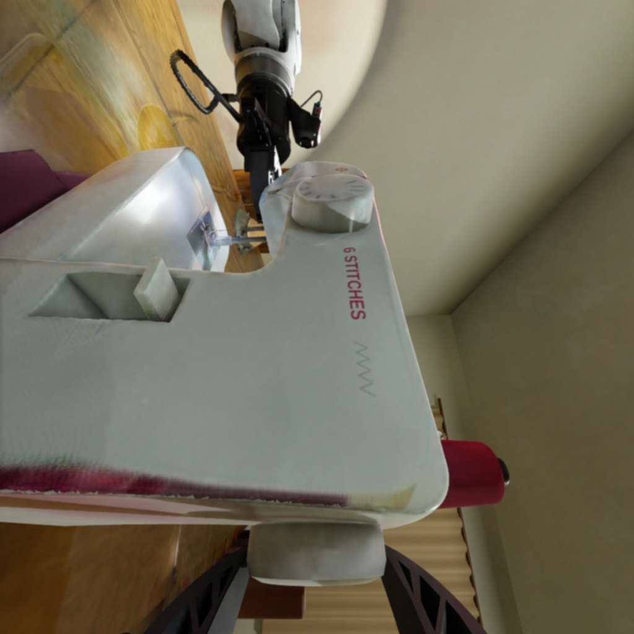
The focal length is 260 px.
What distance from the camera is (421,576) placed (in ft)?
0.38

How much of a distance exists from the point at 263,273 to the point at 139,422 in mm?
89

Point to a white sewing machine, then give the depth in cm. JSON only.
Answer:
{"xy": [260, 395], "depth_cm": 10.1}

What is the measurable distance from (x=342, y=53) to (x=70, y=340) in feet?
4.59

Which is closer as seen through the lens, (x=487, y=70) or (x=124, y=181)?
(x=124, y=181)

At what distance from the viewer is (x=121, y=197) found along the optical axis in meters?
0.21

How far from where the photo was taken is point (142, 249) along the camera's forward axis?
8.32 inches

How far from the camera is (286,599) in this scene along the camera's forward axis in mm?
570

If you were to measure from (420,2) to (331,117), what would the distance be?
45.9 centimetres

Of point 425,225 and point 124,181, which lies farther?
point 425,225

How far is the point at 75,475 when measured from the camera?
0.08 meters

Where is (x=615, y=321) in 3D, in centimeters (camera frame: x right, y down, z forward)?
(154.9, 2.4, 136.4)

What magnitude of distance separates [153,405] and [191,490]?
3.1cm

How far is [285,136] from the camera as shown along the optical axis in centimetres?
34.2

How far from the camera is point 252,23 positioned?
1.064 ft

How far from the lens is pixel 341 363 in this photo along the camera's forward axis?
0.12 metres

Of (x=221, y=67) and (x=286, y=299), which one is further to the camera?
(x=221, y=67)

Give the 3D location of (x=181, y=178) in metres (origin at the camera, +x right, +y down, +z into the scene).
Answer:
(-0.144, -0.146, 0.278)
